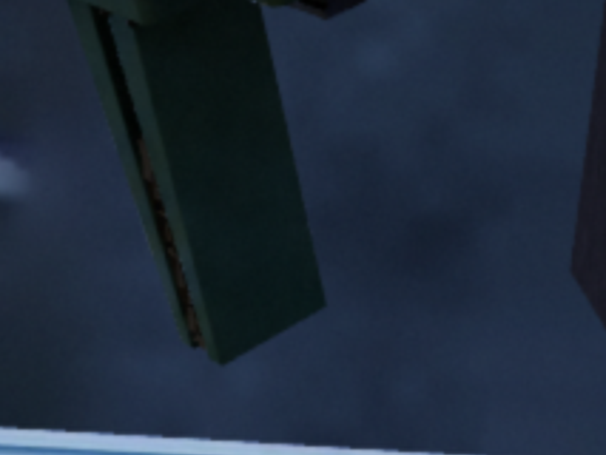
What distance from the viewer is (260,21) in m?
0.37

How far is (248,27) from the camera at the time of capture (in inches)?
14.42

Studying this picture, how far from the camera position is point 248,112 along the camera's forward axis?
372 mm

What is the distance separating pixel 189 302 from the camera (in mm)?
389

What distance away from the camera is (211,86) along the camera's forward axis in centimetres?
36.6

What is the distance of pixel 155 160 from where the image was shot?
0.37 meters

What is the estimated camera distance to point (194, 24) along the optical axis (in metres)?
0.36

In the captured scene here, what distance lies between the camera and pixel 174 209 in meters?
0.37

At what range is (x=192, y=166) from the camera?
0.37 metres
